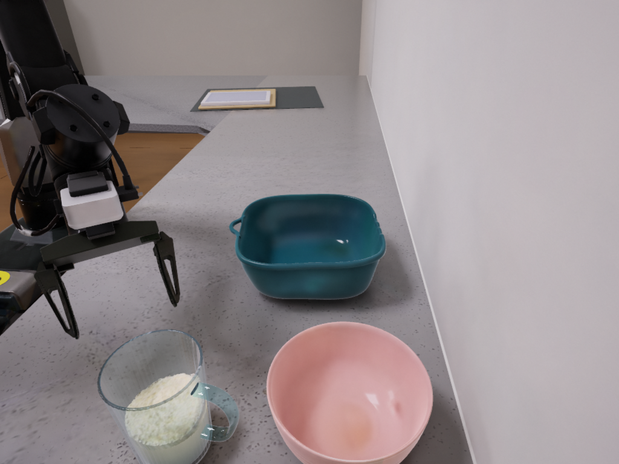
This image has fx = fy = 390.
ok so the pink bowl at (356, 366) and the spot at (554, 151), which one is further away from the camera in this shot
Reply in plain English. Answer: Looking at the pink bowl at (356, 366) and the spot at (554, 151), the one further back is the pink bowl at (356, 366).
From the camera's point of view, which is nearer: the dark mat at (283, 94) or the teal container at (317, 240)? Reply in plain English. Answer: Of the dark mat at (283, 94) and the teal container at (317, 240), nearest the camera position is the teal container.
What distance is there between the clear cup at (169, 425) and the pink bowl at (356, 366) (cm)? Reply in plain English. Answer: The clear cup at (169, 425) and the pink bowl at (356, 366) sit about 20.0 cm from each other.
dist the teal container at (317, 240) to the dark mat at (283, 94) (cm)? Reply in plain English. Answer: Measured in 3D, the distance from the teal container at (317, 240) to the dark mat at (283, 94) is 124.3 cm.
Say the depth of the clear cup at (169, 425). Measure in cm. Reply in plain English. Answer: The clear cup at (169, 425) appears at a camera distance of 30.9 cm.
